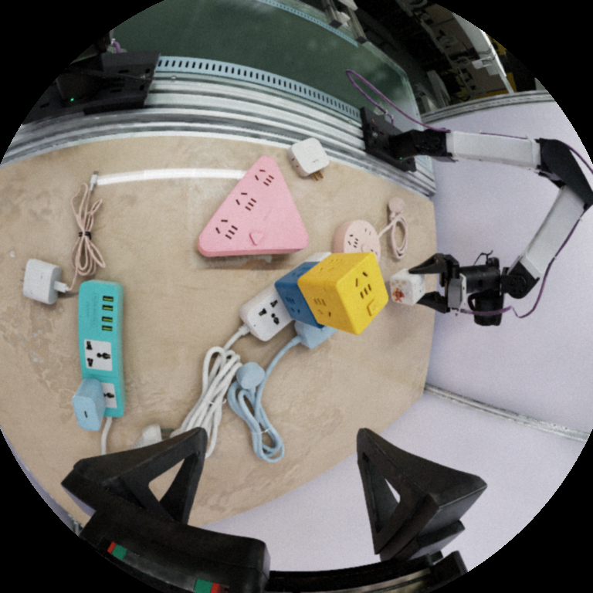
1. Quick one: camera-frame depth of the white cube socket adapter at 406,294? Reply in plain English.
From the viewpoint of this photo, the white cube socket adapter at 406,294 is 401 millimeters away.
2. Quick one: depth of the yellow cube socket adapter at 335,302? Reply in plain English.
From the viewpoint of this photo, the yellow cube socket adapter at 335,302 is 193 millimeters away.
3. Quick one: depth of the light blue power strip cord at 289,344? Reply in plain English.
From the viewpoint of this photo, the light blue power strip cord at 289,344 is 322 millimeters away.
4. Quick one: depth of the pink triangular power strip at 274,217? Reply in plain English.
From the viewpoint of this photo, the pink triangular power strip at 274,217 is 259 millimeters away.
